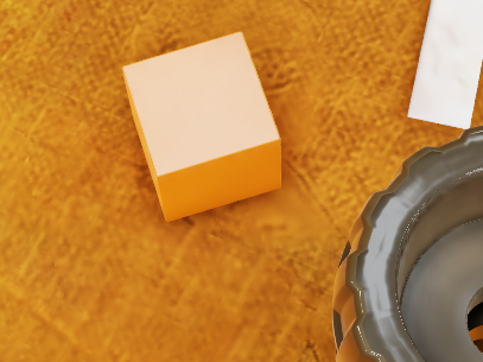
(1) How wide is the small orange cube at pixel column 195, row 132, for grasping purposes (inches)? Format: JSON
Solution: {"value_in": 1.0}
